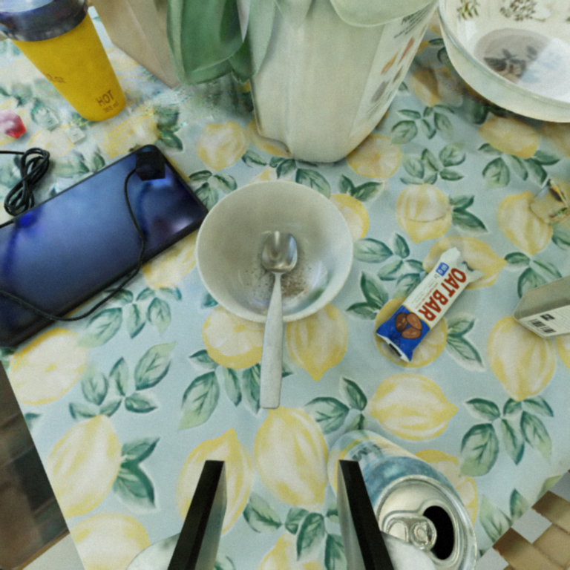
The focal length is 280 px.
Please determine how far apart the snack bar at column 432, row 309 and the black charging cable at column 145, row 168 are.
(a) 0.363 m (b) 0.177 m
(a) 0.363 m

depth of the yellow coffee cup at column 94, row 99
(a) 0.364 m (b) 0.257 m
(a) 0.364 m

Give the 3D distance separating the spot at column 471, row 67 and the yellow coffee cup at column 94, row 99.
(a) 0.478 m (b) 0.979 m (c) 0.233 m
(a) 0.478 m

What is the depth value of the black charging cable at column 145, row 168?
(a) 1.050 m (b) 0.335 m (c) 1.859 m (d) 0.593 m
(b) 0.335 m

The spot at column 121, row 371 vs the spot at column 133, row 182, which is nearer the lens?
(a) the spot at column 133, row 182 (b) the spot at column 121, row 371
(b) the spot at column 121, row 371

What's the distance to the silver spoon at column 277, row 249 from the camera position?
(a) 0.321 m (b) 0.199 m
(a) 0.321 m

